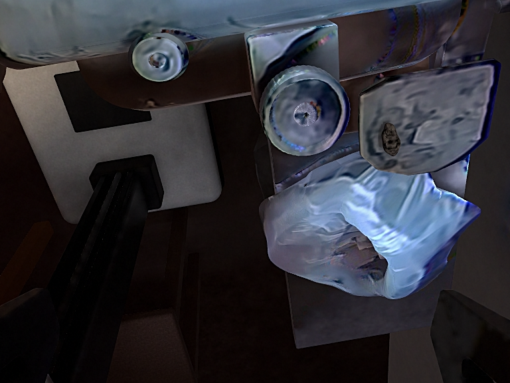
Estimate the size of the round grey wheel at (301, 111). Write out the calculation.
Real span ≈ 4.8 cm
Endpoints: (271, 142), (335, 79)
Span in the image = sqrt((335 - 271)^2 + (142 - 79)^2) = 90 px
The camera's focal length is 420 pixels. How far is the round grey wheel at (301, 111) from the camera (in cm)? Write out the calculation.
Depth = focal length * real span / span in the image = 420 * 4.8 / 90 = 22.4 cm
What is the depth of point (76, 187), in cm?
115.4
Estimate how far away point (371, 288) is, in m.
0.562
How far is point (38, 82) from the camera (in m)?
1.007
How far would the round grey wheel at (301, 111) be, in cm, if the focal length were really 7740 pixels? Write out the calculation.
Depth = focal length * real span / span in the image = 7740 * 4.8 / 90 = 412.8 cm
